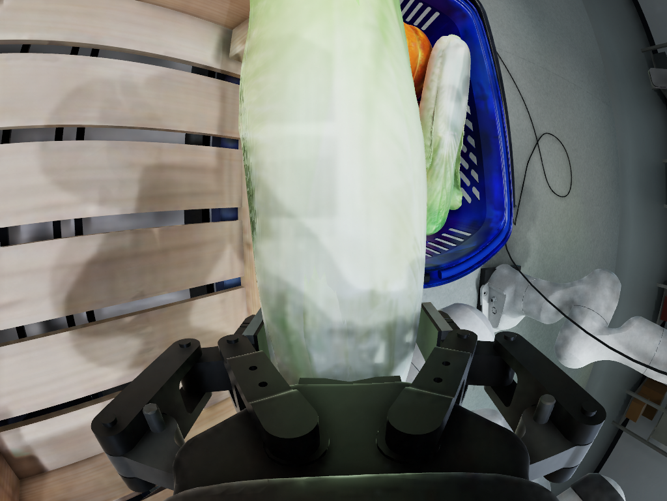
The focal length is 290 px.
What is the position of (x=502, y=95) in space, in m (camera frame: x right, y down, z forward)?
(0.254, -0.233, 0.345)

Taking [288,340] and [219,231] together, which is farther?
[219,231]

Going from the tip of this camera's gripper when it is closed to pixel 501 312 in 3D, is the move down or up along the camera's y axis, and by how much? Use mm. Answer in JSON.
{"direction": "down", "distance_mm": 143}

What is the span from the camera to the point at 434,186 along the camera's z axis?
39.6cm

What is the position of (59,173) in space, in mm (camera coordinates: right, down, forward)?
(-209, -59, 147)

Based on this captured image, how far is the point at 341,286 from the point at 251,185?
4.9cm

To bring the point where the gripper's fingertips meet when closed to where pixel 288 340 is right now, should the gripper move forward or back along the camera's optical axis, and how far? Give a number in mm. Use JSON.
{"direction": "back", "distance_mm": 44}

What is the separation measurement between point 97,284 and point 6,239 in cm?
14.9

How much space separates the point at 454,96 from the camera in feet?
1.125

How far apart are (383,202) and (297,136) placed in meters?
0.037

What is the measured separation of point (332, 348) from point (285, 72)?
99mm

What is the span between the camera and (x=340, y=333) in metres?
0.101

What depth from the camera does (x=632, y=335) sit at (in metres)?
0.356

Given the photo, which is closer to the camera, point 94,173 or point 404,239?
point 404,239

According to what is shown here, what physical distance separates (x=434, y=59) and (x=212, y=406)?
53.3cm

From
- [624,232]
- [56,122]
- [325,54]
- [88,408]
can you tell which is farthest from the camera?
[624,232]

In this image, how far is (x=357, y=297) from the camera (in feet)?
0.329

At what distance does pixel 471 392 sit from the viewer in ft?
2.880

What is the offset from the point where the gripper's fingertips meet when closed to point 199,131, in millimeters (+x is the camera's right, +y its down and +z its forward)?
(-137, -152, 98)

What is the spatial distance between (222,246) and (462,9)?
1.607 feet

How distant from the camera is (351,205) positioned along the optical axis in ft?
0.308

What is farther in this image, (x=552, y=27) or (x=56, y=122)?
(x=552, y=27)

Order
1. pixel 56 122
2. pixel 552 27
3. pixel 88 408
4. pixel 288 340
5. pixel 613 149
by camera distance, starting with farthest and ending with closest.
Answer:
pixel 613 149 > pixel 552 27 > pixel 88 408 > pixel 56 122 > pixel 288 340

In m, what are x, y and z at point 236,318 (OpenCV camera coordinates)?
(-0.108, 0.075, 0.309)

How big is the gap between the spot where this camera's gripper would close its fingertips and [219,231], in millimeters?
190

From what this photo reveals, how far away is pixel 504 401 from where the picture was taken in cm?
8.4

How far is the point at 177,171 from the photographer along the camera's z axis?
23.5cm
